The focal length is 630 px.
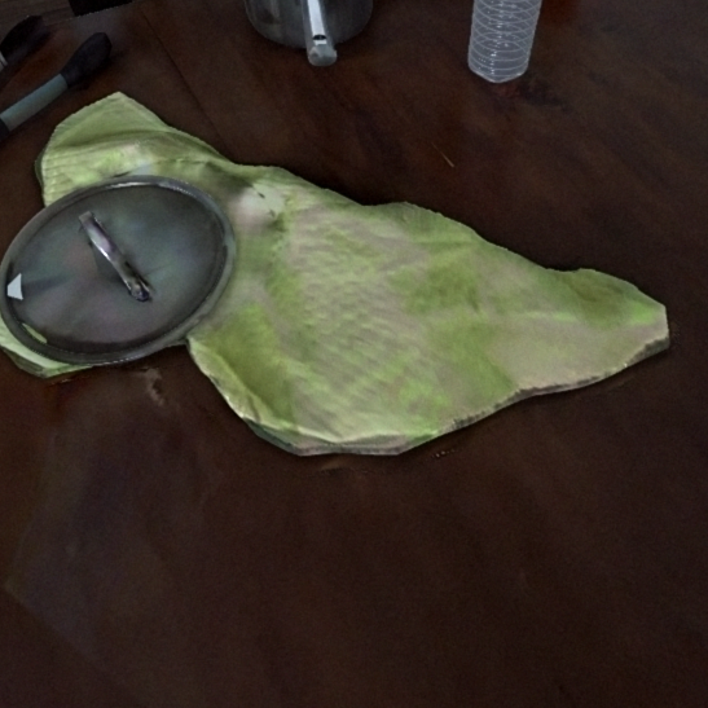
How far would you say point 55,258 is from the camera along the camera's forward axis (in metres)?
0.547

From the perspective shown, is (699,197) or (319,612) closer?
(319,612)

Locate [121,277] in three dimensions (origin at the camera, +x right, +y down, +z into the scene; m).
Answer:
(-0.185, -0.059, 0.527)

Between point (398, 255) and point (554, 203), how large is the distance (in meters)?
0.163

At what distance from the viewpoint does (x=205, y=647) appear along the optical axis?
1.284ft

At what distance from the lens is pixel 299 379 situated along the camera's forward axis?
472 millimetres

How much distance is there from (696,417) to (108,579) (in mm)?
434

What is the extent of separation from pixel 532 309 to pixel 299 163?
0.872ft

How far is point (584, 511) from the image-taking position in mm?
423

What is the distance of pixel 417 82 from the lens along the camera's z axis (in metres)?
0.673

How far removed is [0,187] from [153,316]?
0.227m

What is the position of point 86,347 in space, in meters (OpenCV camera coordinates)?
(-0.205, -0.003, 0.505)

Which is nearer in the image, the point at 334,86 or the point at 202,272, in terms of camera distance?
the point at 202,272

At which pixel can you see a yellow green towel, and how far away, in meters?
(347, 321), 0.488 meters

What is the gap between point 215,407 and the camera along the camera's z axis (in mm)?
481

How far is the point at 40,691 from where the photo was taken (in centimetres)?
38.4

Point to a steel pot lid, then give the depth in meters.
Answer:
[114, 271], 0.531 meters

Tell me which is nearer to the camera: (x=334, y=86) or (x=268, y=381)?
(x=268, y=381)

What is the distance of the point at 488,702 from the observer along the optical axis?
1.197 ft
